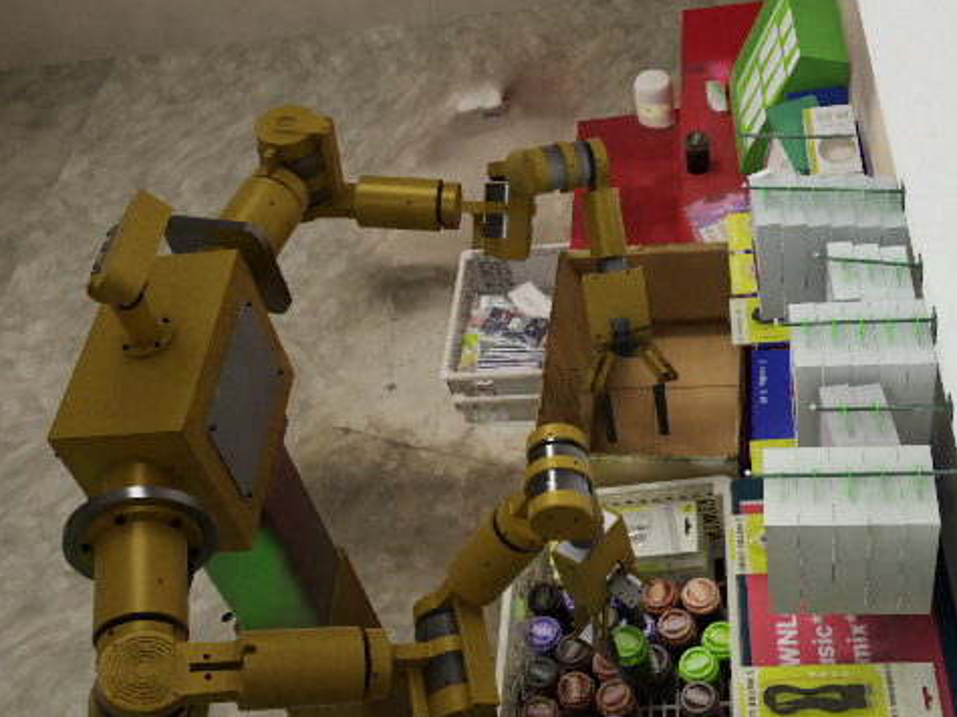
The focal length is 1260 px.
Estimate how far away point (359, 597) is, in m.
2.07
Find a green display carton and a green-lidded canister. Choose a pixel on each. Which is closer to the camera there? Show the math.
Green display carton: at (802, 61), depth ≈ 221.1 cm
Green-lidded canister: at (633, 661), depth ≈ 153.7 cm
Comparison: 153.7 < 221.1
Closer to the camera: green-lidded canister
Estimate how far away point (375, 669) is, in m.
1.33
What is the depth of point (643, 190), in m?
2.85
